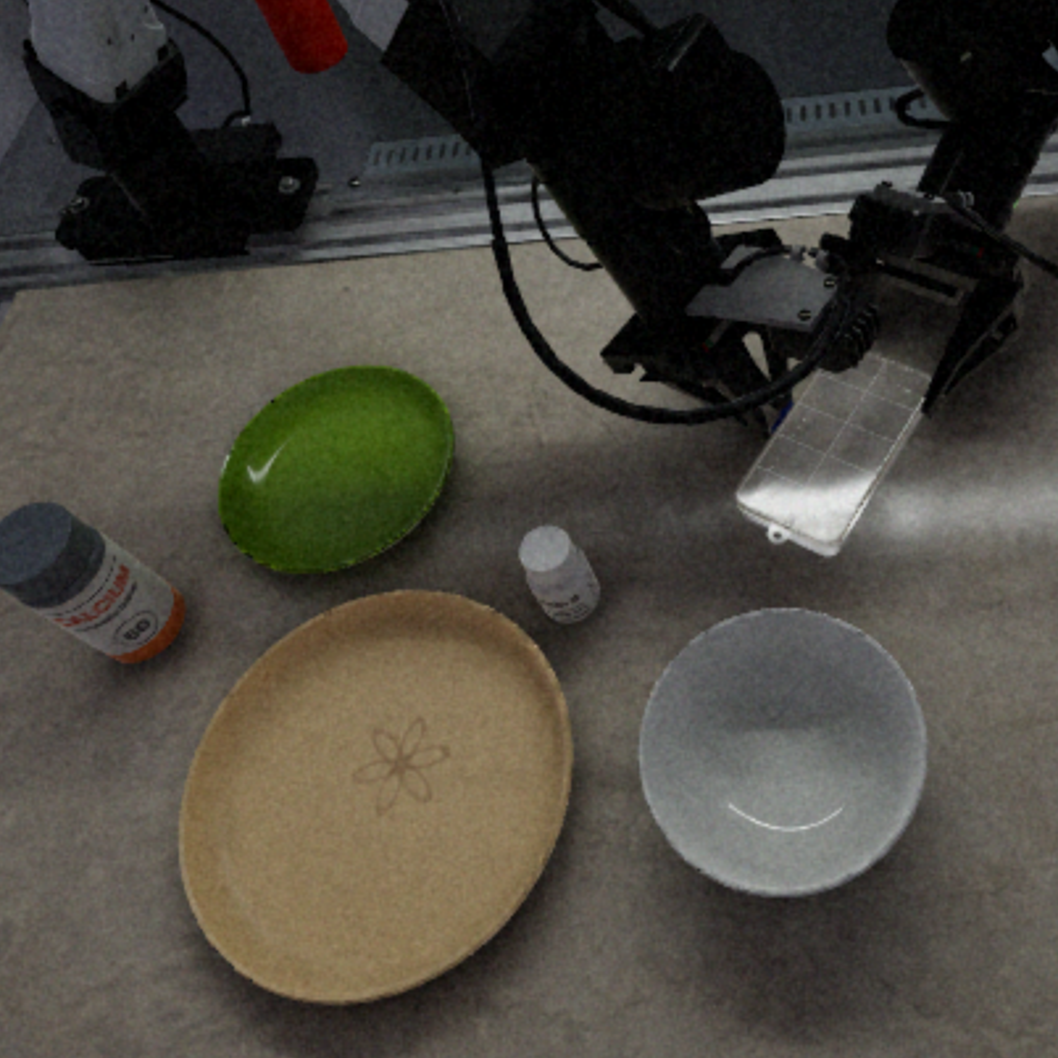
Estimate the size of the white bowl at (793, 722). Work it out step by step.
Actual size ≈ 12.9 cm
Opposite edges: (637, 752), (928, 752)
Size in pixels = 928 − 637 = 291 px
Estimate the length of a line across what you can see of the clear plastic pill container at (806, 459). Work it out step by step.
Actual size ≈ 7.4 cm
Opposite edges: (776, 413), (884, 477)
Size in pixels = √((884 − 776)² + (477 − 413)²) = 126 px
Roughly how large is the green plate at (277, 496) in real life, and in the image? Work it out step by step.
Actual size ≈ 15.2 cm
Opposite edges: (247, 557), (423, 381)
Size in pixels = √((423 − 247)² + (557 − 381)²) = 249 px
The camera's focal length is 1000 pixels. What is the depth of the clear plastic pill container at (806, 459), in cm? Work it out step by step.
Depth = focal length × actual size / size in pixels = 1000 × 7.4 / 126 = 58.7 cm
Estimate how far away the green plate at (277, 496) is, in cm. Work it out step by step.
Depth = focal length × actual size / size in pixels = 1000 × 15.2 / 249 = 61.0 cm
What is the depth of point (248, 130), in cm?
81.4
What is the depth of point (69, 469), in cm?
67.2
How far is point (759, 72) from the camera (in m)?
0.437
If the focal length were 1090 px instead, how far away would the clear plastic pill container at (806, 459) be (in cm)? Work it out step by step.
Depth = focal length × actual size / size in pixels = 1090 × 7.4 / 126 = 64.0 cm
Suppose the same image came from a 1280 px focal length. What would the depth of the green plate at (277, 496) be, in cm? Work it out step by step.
Depth = focal length × actual size / size in pixels = 1280 × 15.2 / 249 = 78.1 cm
